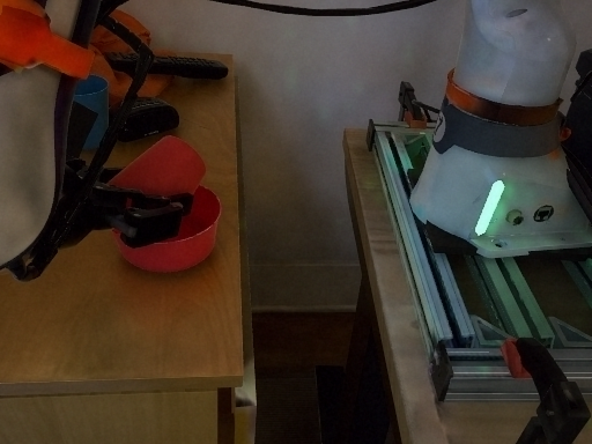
Q: In this picture, how far from the camera is the black remote at (209, 73), in millimeters? Format: JSON
A: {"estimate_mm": 970}
Q: The spot at pixel (21, 121) and the spot at pixel (412, 6): which is further from the camera? Format: JSON
A: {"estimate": "spot at pixel (412, 6)"}
Q: I'd like to know which is nearer the camera: the spot at pixel (553, 152) or the spot at pixel (281, 264). Format: JSON
A: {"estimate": "spot at pixel (553, 152)"}
Q: Depth-wise, which is further back, the spot at pixel (488, 29) or the spot at pixel (298, 278)? Format: JSON
A: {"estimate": "spot at pixel (298, 278)"}
Q: The spot at pixel (305, 443) — depth, in millimeters? Format: JSON
A: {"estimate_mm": 1260}
